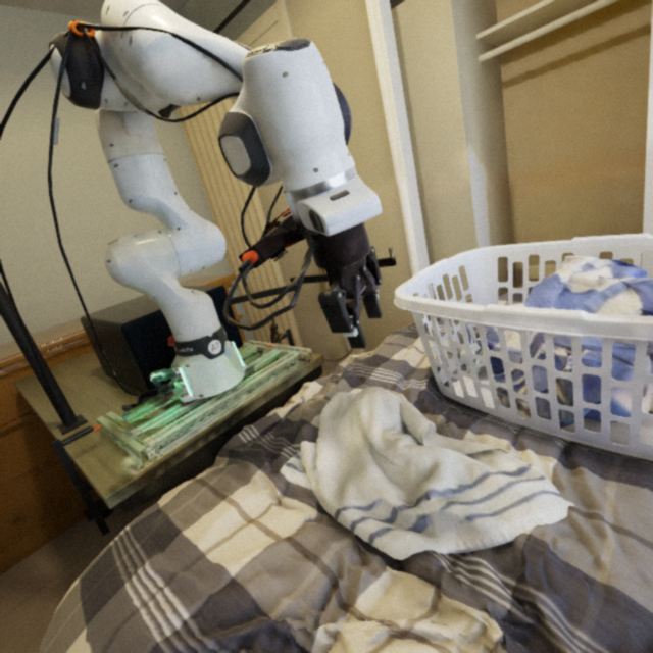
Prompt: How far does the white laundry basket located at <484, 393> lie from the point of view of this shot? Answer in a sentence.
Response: In this image, the depth of the white laundry basket located at <484, 393> is roughly 29.8 in.

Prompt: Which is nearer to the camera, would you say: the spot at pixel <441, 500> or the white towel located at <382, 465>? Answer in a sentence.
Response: Comparing the spot at pixel <441, 500> and the white towel located at <382, 465>, the smaller distance from the camera belongs to the spot at pixel <441, 500>.

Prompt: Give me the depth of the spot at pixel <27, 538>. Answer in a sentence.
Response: The spot at pixel <27, 538> sits 62.3 in from the camera.

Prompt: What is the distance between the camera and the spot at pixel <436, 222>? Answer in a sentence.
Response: The camera sees the spot at pixel <436, 222> at a depth of 75.1 in.

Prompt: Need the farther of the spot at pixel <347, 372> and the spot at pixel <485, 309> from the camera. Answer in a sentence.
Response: As for the spot at pixel <347, 372> and the spot at pixel <485, 309>, the farther away is the spot at pixel <347, 372>.

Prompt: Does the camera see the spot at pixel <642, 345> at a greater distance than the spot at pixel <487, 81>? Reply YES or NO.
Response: NO

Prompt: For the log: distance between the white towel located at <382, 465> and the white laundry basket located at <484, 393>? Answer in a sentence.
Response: The white towel located at <382, 465> and the white laundry basket located at <484, 393> are 13.0 in apart.

